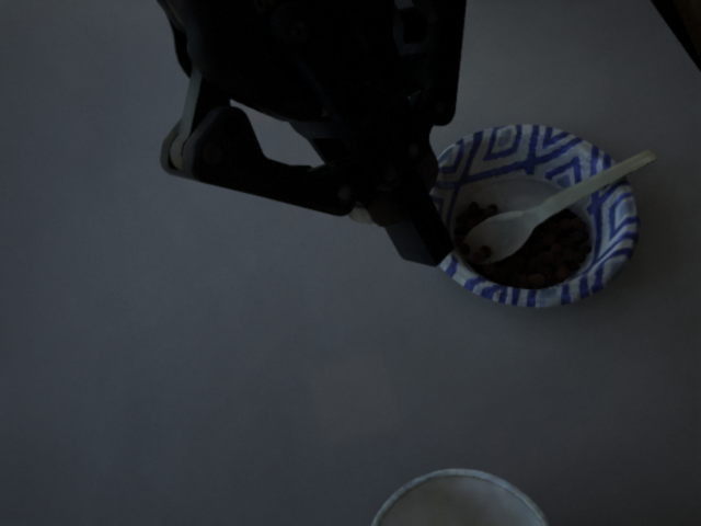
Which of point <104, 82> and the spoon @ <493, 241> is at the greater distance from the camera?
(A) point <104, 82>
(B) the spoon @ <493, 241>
(A)
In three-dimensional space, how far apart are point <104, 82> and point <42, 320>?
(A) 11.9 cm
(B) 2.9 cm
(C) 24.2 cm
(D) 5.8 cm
(C)
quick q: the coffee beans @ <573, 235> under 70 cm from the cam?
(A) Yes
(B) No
(A)
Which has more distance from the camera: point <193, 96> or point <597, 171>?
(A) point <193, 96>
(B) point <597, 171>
(B)
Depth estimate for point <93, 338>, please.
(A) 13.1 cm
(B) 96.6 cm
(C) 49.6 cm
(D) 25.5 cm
(C)
